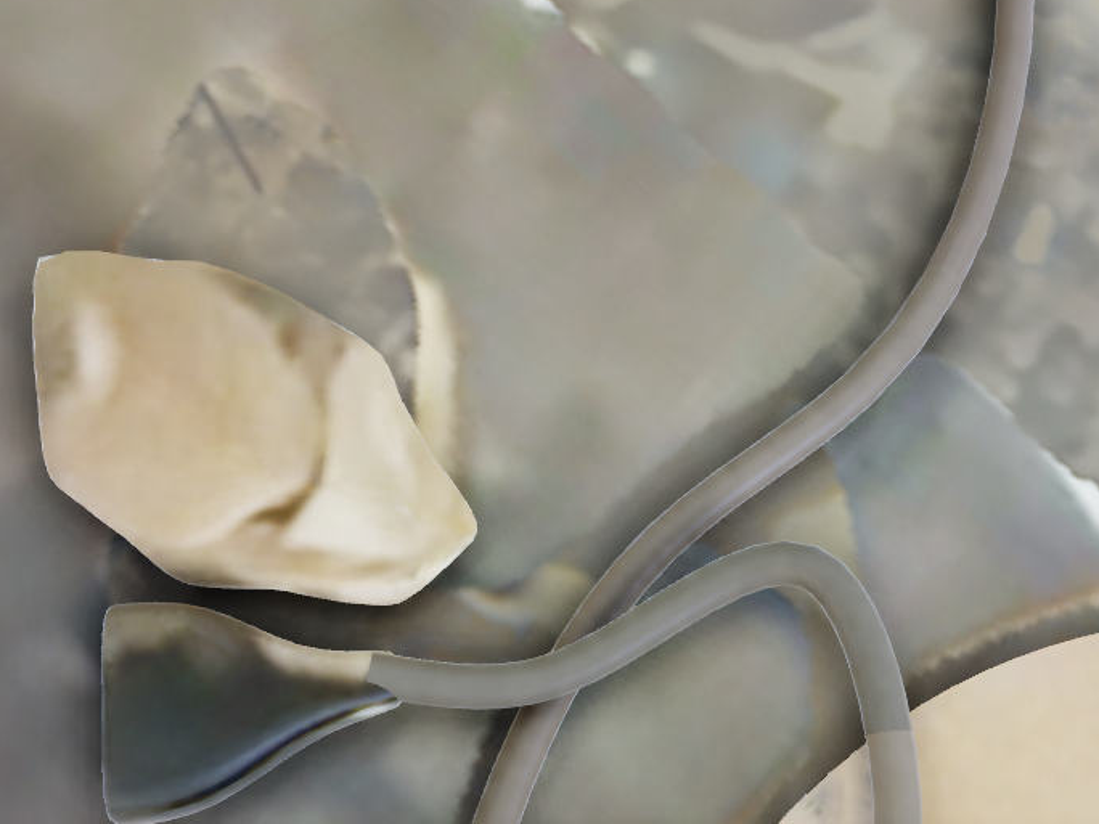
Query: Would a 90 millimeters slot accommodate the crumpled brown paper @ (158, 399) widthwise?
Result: Yes.
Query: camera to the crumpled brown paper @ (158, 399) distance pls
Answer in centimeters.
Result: Around 21.8 centimeters.
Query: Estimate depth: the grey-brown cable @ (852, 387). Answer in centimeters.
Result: Around 24.0 centimeters.
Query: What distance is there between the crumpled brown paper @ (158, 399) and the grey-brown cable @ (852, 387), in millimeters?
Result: Around 111 millimeters.
